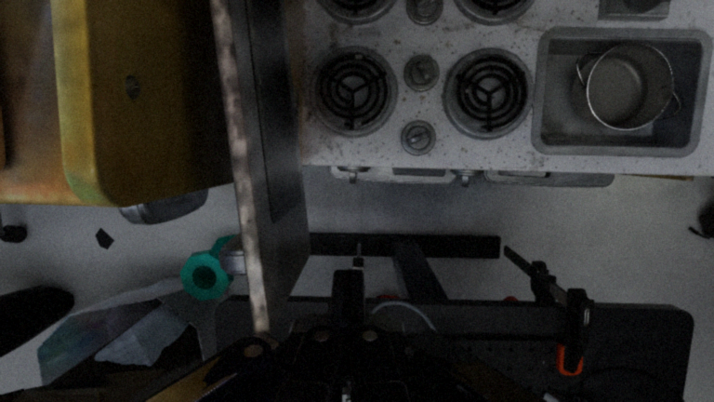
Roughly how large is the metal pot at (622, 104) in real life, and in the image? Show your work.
True span: about 12.8 cm
Edge pixels: (613, 47), (633, 129)
Span in pixels = sqrt((633 - 613)^2 + (129 - 47)^2) = 84 px
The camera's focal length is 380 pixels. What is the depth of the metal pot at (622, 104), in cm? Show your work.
Depth = focal length * true span / span in pixels = 380 * 12.8 / 84 = 57.9 cm
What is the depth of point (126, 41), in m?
0.15
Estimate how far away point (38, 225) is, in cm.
120.1
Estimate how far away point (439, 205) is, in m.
1.17
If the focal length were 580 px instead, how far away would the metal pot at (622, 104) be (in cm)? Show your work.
Depth = focal length * true span / span in pixels = 580 * 12.8 / 84 = 88.4 cm
